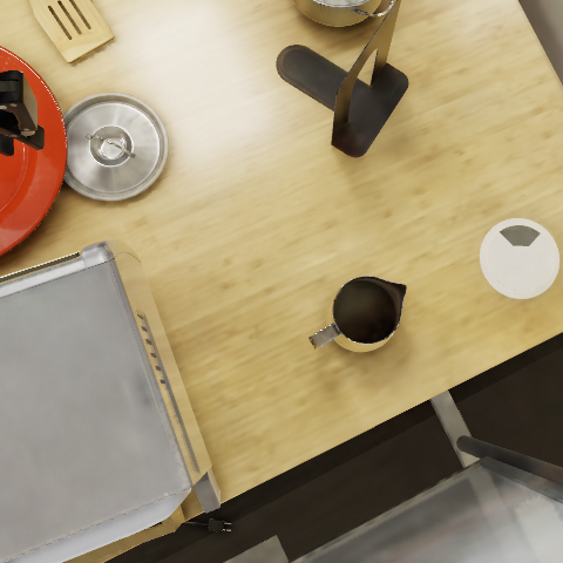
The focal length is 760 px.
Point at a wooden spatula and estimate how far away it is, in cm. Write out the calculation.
Pixel: (85, 40)
Opposite edges: (48, 35), (93, 5)
Apparent size = √((93 − 48)² + (35 − 5)²) = 54 px
Actual size ≈ 5.9 cm
Distance from the camera = focal length × actual size ÷ apparent size = 760 × 5.9 ÷ 54 = 83.0 cm
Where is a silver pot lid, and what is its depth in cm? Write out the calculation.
Pixel: (104, 148)
Opposite edges: (116, 91), (116, 200)
Apparent size = 200 − 91 = 109 px
Actual size ≈ 12.1 cm
Distance from the camera = focal length × actual size ÷ apparent size = 760 × 12.1 ÷ 109 = 84.4 cm
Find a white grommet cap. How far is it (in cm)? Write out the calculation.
Pixel: (503, 259)
Opposite edges: (488, 261), (552, 262)
Apparent size = √((552 − 488)² + (262 − 261)²) = 64 px
Actual size ≈ 7.3 cm
Distance from the camera = focal length × actual size ÷ apparent size = 760 × 7.3 ÷ 64 = 86.7 cm
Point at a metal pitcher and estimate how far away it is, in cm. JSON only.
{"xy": [353, 327], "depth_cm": 81.4}
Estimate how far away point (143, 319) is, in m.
0.621
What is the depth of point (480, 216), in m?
0.849
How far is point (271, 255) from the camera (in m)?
0.817
